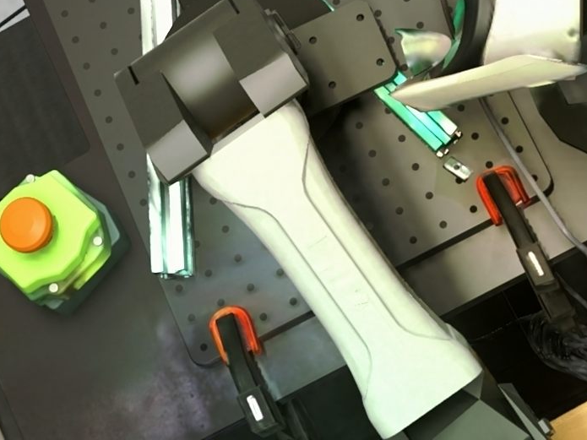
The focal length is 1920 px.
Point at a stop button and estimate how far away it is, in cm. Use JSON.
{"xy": [69, 241], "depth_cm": 143.8}
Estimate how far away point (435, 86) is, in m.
1.297
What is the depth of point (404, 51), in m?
1.349
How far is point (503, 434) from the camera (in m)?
1.032
